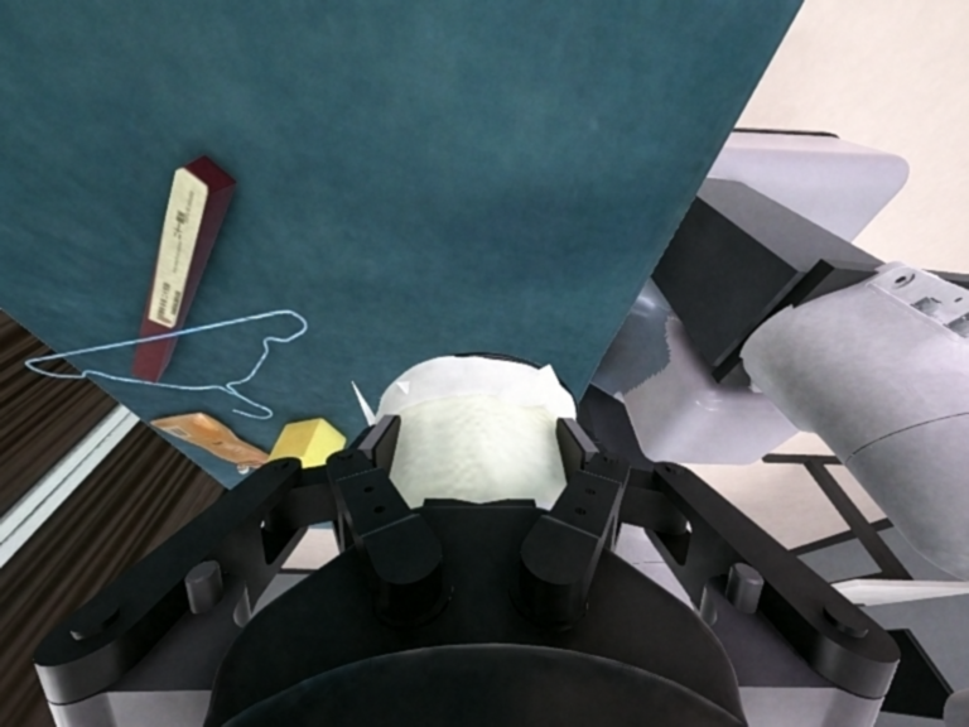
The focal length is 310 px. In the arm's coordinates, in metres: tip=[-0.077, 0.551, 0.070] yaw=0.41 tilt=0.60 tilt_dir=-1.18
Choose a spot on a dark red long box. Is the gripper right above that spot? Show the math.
Dark red long box: pixel (193, 201)
Where the gripper would land: (480, 382)
Offset right in the image ≈ -0.227 m
Offset up in the image ≈ 0.040 m
Image right, in the arm's axes = (cos(yaw), sin(yaw)) = (cos(0.41), sin(0.41)) = (0.917, 0.399)
Image up, in the arm's axes = (-sin(yaw), cos(yaw)) = (-0.399, 0.917)
Move = offset right × image right + offset up × image up = -0.227 × (0.917, 0.399) + 0.040 × (-0.399, 0.917) = (-0.224, -0.054) m
Goal = tip + move = (-0.077, 0.551) + (-0.224, -0.054) = (-0.301, 0.497) m
Length of the move = √((-0.224)² + (-0.054)²) = 0.230 m
Lined up (within 0.02 m)? 0.230 ≥ 0.02, so no
